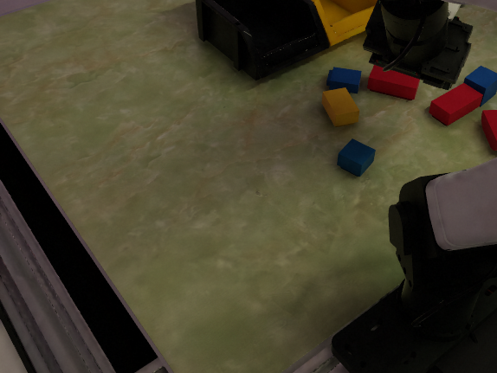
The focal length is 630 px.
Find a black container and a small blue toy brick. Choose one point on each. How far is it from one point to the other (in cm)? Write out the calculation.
Black container: pixel (269, 41), depth: about 92.6 cm
Small blue toy brick: pixel (355, 158), depth: about 71.9 cm
Gap in the image plane: about 18.8 cm
Depth gap = 92.6 - 71.9 = 20.7 cm
Straight-line distance = sqrt(gap in the image plane^2 + depth gap^2) = sqrt(18.8^2 + 20.7^2) = 28.0 cm
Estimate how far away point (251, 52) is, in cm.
81.6
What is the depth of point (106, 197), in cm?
69.9
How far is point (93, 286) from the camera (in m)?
0.708
